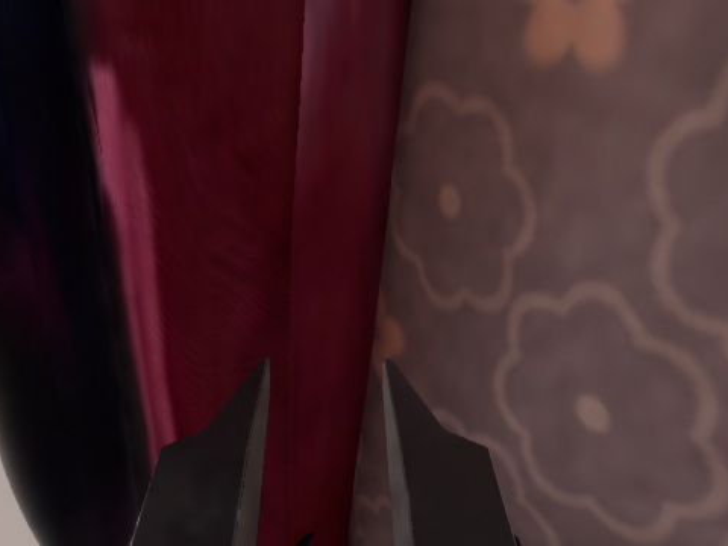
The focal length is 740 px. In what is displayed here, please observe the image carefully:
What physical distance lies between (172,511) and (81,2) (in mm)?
105

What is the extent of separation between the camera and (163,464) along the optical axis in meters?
0.10

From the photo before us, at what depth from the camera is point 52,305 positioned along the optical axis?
176mm

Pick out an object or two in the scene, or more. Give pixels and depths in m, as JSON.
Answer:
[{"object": "dark folded cloth", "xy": [38, 354], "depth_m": 0.184}]

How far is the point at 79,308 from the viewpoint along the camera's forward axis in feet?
0.60

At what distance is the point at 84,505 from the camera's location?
0.735 ft

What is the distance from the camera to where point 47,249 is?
0.17 metres

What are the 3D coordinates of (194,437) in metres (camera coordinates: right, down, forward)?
(-0.024, 0.023, 0.104)

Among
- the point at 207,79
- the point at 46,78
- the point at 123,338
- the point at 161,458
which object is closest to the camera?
the point at 161,458

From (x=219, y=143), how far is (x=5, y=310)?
7.2cm

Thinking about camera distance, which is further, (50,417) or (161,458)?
(50,417)

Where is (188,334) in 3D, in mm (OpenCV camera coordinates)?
(-40, 14, 166)

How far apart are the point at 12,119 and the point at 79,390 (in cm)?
7.7

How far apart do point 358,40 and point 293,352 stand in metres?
0.07

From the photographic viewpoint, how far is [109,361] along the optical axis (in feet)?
0.68

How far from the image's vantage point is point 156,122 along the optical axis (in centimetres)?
14.1

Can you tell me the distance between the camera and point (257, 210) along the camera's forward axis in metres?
0.15

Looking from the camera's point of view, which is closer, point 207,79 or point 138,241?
point 207,79
